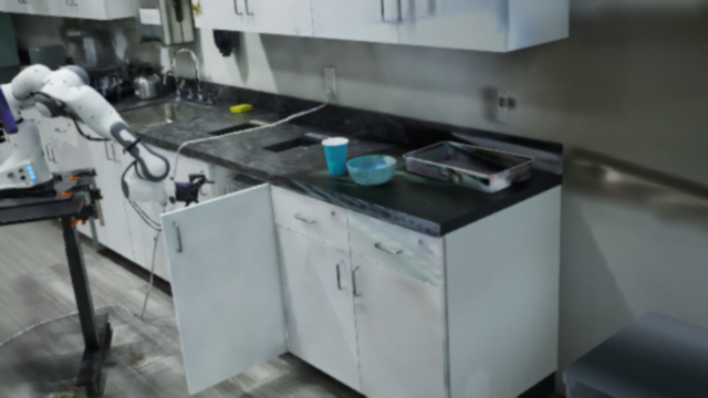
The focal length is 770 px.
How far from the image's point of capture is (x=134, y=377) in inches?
126.41

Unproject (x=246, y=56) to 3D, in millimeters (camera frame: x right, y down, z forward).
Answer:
(-541, -713, 3879)

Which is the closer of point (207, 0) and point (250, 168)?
point (250, 168)

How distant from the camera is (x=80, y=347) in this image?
11.433 feet

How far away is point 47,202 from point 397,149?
1.356m

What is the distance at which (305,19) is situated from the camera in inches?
114.99

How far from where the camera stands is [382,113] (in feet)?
10.489

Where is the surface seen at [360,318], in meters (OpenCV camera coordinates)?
(0.021, 0.418, 2.691)

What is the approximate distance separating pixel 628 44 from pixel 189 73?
2701 mm

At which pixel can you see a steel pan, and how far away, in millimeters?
(459, 166), 2764 millimeters

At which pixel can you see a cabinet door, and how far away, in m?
[216, 258], 2.820 m

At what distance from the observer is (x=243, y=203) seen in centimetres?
284.7

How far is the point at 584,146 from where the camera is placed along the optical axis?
2522 millimetres

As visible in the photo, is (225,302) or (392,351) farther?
(225,302)

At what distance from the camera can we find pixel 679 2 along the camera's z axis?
7.092 ft

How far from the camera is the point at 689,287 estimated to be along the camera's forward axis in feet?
7.787

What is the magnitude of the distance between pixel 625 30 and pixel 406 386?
4.358 ft

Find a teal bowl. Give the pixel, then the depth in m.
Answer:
(374, 164), 2.741 m

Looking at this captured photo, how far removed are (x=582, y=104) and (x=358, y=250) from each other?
868mm

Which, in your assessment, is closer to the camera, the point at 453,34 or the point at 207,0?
the point at 453,34
